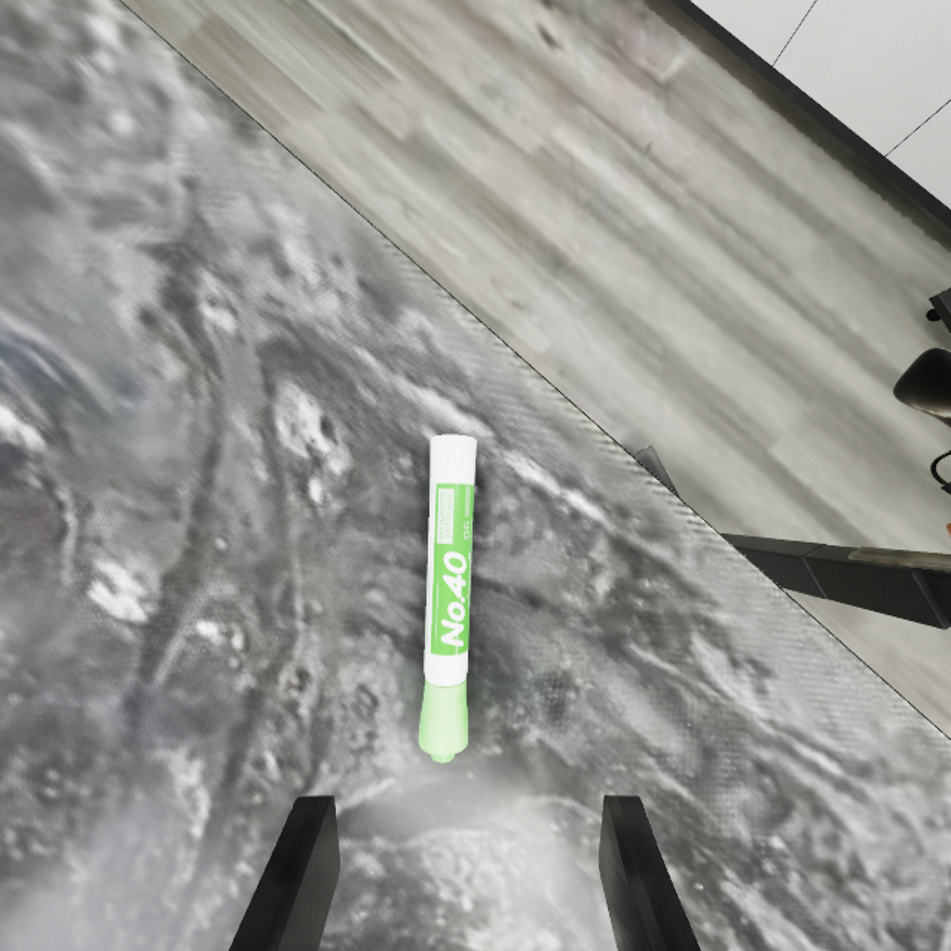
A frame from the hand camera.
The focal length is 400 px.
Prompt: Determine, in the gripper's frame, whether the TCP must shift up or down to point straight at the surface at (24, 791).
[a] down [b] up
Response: a

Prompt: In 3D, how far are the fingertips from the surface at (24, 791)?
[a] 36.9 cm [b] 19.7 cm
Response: b

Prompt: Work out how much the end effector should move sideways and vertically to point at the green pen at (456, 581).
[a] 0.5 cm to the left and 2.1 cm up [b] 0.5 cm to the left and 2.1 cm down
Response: a

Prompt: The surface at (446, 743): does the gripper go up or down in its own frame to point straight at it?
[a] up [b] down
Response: b

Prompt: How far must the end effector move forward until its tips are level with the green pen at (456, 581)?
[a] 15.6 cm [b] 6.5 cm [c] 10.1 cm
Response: b

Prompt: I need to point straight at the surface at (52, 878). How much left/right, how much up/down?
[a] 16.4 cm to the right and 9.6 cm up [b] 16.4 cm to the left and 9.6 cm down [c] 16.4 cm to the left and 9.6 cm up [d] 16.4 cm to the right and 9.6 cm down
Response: b

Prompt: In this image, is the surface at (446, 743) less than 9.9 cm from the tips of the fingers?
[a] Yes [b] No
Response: a

